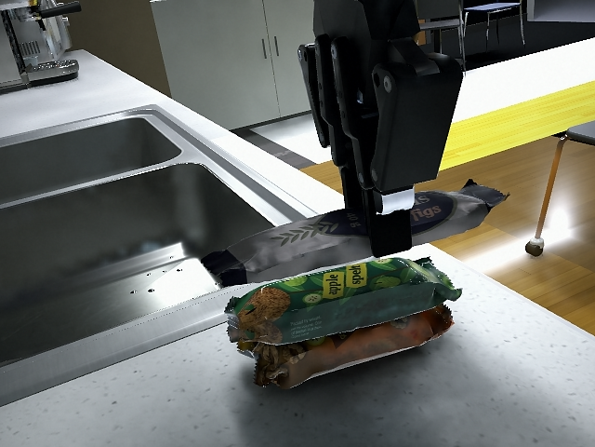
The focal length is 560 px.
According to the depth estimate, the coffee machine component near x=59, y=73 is 1624 mm from the camera.
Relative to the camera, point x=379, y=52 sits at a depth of 225 mm.
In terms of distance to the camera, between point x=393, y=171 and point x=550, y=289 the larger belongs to point x=550, y=289.
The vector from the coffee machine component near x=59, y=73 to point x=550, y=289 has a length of 1675 mm.
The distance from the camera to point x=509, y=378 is 298 mm.
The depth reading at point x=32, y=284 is 713 mm.
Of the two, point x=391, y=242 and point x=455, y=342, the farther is point x=455, y=342.
